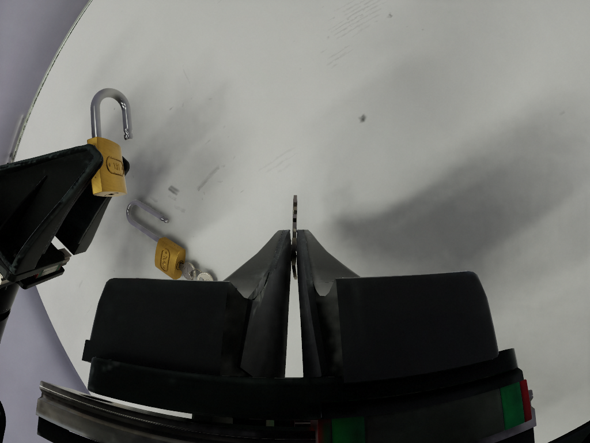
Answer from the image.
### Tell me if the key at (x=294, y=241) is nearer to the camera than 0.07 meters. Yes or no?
no

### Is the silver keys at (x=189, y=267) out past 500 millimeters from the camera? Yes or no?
no

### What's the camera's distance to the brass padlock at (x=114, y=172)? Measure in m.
0.148 meters

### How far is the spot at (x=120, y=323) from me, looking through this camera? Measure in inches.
1.3 inches

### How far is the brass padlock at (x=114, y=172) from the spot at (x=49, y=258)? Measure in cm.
7.5 centimeters

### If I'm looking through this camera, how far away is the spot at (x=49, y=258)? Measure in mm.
143 millimeters

